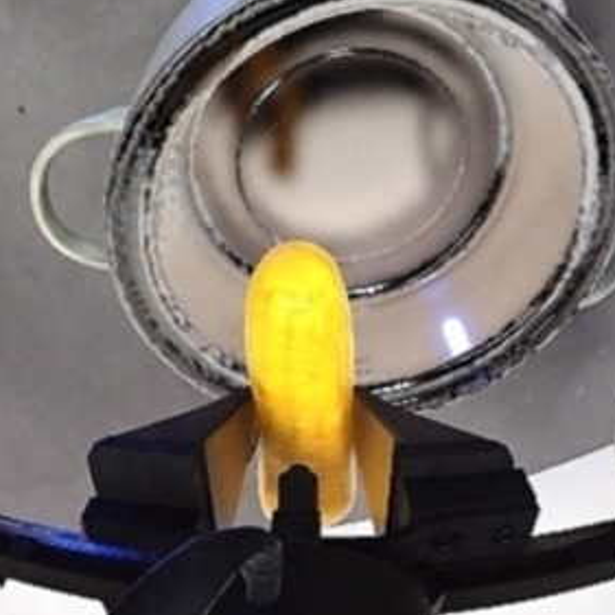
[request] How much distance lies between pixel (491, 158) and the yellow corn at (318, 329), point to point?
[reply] Approximately 0.206 meters.
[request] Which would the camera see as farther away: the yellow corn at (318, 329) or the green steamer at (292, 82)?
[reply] The more distant is the green steamer.
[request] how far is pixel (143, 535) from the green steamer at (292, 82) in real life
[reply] Looks like 0.212 meters.
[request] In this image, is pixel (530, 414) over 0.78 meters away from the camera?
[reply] No.
